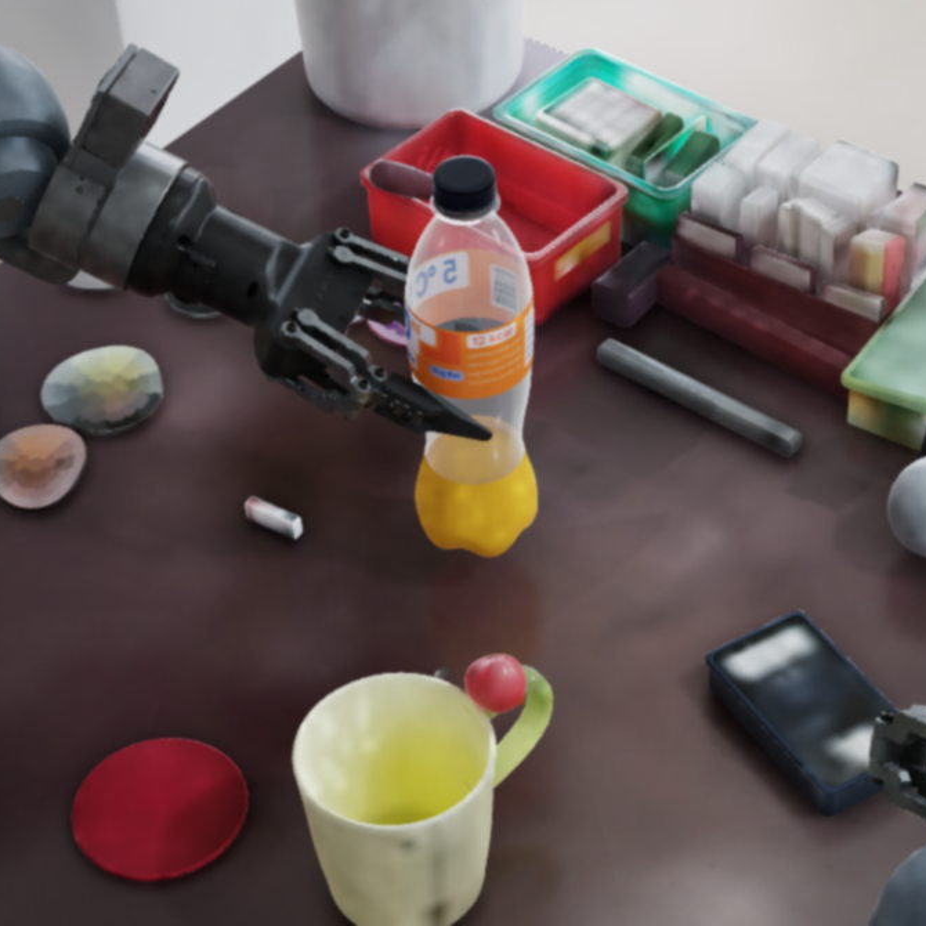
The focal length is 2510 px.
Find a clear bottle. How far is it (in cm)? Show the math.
Position in the image: (469, 285)
Opposite edges: (413, 376), (530, 373)
Size in pixels = √((530 − 413)² + (376 − 373)²) = 117 px
True size ≈ 5.9 cm
Depth = focal length × true size ÷ size in pixels = 2510 × 5.9 ÷ 117 = 126.6 cm
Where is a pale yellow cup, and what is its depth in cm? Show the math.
Position in the image: (371, 756)
Opposite edges: (412, 673), (456, 920)
Size in pixels = √((456 − 412)² + (920 − 673)²) = 251 px
True size ≈ 11.9 cm
Depth = focal length × true size ÷ size in pixels = 2510 × 11.9 ÷ 251 = 119.0 cm
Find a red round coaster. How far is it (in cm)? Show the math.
Position in the image: (180, 799)
Opposite edges: (80, 849), (238, 769)
Size in pixels = √((238 − 80)² + (849 − 769)²) = 177 px
True size ≈ 8.9 cm
Depth = focal length × true size ÷ size in pixels = 2510 × 8.9 ÷ 177 = 126.2 cm
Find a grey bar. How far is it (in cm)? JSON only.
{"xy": [669, 386], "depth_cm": 145.7}
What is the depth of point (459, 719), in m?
1.191
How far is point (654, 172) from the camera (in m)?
1.554
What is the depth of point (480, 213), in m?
1.199
